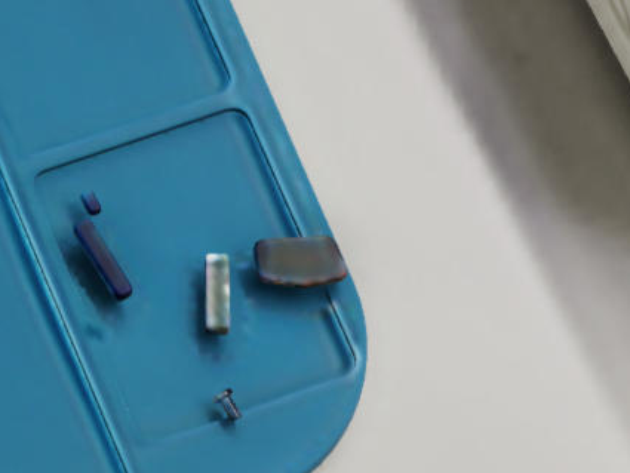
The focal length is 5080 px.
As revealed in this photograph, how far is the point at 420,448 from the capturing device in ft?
1.89

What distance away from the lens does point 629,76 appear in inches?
23.34

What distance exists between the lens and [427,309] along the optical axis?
58.3cm

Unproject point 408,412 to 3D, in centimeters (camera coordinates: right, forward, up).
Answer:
(1.1, 57.7, -2.0)

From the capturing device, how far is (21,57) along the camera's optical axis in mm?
589

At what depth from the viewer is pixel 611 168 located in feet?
1.94

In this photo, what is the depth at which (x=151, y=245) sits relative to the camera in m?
0.58

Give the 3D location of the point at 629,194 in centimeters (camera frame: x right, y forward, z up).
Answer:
(3.7, 59.1, 0.5)

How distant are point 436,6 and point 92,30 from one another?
4.1 cm

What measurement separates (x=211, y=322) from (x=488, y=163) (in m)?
0.04

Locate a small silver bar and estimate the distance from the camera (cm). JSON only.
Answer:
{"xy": [212, 267], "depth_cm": 57.6}

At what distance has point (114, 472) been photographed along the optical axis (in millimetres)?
569

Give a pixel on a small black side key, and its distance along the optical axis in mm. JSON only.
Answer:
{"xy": [120, 291], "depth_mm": 574}

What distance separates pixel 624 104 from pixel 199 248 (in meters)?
0.05

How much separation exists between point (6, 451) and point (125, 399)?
15 millimetres

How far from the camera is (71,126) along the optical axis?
1.923ft
